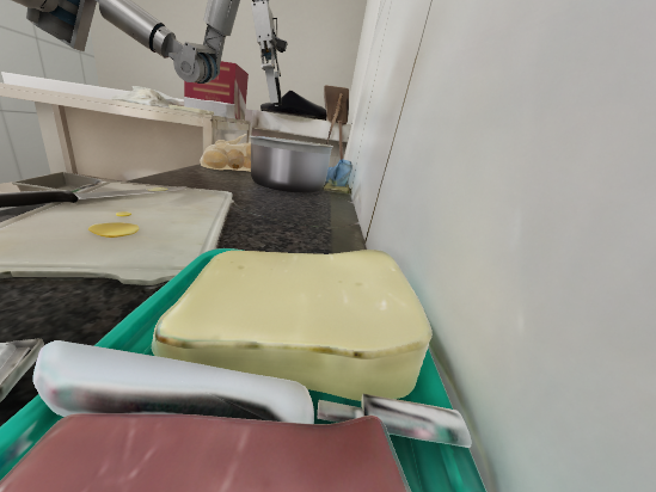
Out of the deep metal pot at (x=295, y=165) and the point at (x=317, y=326), closest to the camera is the point at (x=317, y=326).
Taking depth into account, the crumpled white sheet at (x=155, y=97) and the point at (x=545, y=244) are 52.8 inches apart.
The white cutting board at (x=28, y=240) lies at roughly 10.3 inches from the camera.
The crumpled white sheet at (x=155, y=97) sits deeper in the scene than the point at (x=491, y=66), by 31.3 inches.
